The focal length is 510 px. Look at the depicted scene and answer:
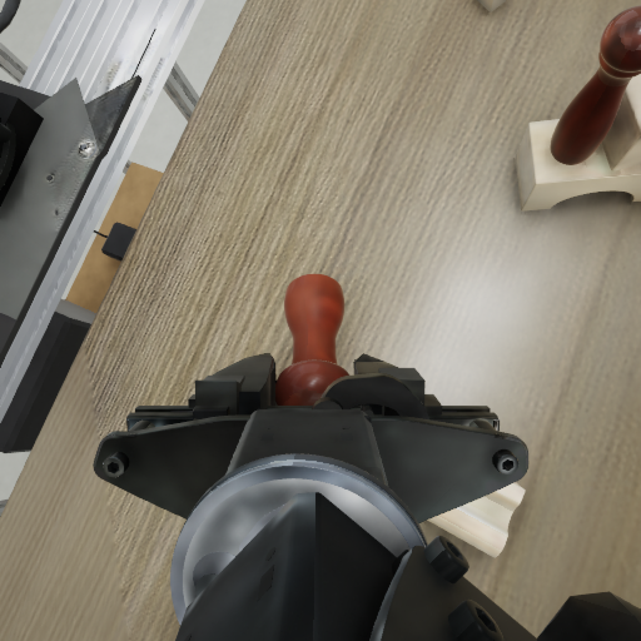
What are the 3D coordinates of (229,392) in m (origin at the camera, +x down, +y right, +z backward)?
(0.019, -0.024, -0.131)

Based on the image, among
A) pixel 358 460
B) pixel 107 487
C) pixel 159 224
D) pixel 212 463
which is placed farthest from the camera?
pixel 159 224

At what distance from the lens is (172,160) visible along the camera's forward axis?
285 mm

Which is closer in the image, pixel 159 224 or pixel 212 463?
pixel 212 463

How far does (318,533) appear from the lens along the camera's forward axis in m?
0.06

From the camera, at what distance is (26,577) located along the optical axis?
25.4cm

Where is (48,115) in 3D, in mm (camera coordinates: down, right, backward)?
(-120, -160, -297)

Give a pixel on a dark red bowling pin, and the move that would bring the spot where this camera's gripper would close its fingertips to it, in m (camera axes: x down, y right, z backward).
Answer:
(612, 71), offset (-0.101, 0.094, 0.024)

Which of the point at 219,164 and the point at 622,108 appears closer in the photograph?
the point at 622,108

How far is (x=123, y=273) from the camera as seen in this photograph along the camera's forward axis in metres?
0.28

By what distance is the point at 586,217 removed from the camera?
0.24 meters

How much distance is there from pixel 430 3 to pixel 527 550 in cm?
27.9

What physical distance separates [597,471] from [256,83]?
261 millimetres

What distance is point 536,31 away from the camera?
0.859 ft

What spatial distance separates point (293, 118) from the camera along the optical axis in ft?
0.91

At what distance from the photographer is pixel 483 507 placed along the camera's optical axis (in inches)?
7.93

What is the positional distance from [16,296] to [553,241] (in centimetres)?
28.1

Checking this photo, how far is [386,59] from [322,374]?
196mm

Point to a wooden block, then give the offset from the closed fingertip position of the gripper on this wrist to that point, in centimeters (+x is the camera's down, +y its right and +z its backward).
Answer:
[547,187], offset (-8.0, 10.1, -3.7)
